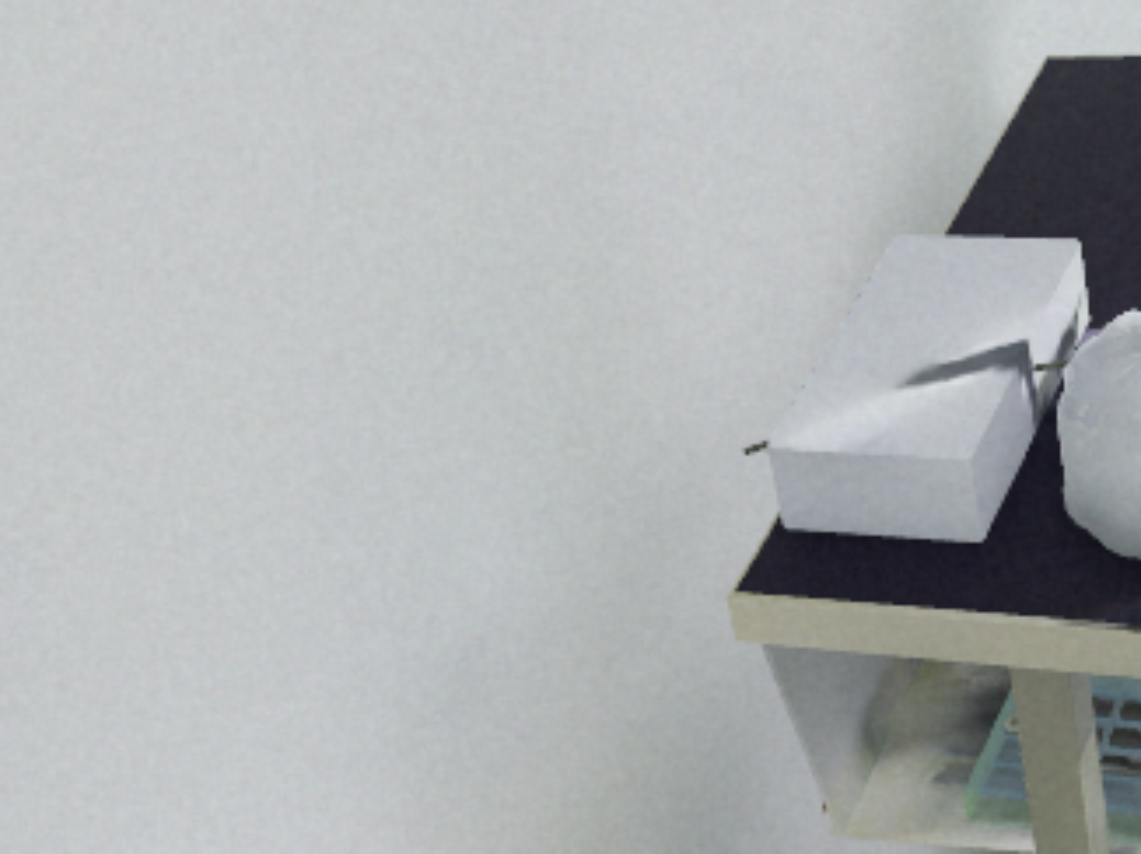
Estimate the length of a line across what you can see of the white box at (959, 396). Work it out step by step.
Actual size ≈ 14.2 cm
Opposite edges: (833, 336), (1035, 433)
Apparent size = sqrt((1035 - 833)^2 + (433 - 336)^2) = 224 px
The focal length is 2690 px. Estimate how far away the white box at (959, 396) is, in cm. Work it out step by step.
Distance = focal length * actual size / apparent size = 2690 * 14.2 / 224 = 170.5 cm
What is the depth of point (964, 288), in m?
1.74
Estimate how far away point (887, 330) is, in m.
1.72
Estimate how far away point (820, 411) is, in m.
1.65
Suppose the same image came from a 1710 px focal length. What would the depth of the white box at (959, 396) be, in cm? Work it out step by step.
Distance = focal length * actual size / apparent size = 1710 * 14.2 / 224 = 108.4 cm
